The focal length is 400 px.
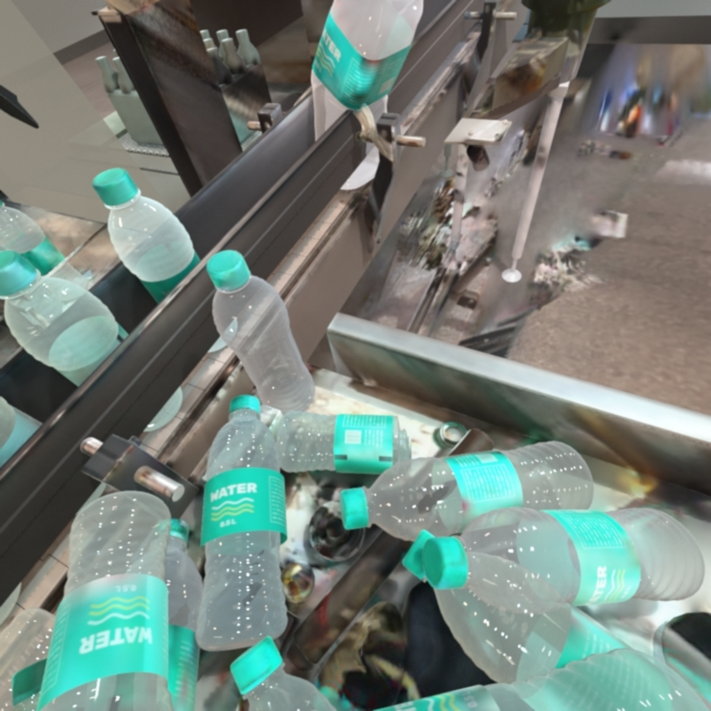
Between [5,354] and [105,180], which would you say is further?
[5,354]

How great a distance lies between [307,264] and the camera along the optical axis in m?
0.573

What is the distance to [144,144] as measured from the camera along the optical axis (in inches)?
46.67

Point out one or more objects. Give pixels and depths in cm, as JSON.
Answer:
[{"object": "clear bottle", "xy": [51, 331], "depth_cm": 29.9}, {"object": "brown pipe", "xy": [354, 580], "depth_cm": 33.3}, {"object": "unlabelled bottle", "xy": [284, 375], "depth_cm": 40.3}, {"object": "plastic bottle", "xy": [603, 549], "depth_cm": 26.9}]

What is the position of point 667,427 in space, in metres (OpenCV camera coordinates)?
(0.256, 0.059, 0.324)

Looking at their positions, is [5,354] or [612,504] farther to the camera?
[5,354]

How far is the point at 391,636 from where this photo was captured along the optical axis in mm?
305

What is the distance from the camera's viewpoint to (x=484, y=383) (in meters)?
0.381

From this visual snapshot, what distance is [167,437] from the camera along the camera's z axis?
0.423m

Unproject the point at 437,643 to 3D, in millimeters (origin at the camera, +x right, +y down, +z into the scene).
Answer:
(62, 217, 298)

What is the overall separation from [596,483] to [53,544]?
0.519 m

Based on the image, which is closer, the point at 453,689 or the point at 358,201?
the point at 453,689

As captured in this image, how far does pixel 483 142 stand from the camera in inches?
29.23

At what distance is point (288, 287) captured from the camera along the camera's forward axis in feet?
1.802

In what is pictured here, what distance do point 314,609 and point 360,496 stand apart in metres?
0.108

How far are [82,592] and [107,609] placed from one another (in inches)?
0.86

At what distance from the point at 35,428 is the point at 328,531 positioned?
26.3cm

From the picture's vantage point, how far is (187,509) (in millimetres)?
417
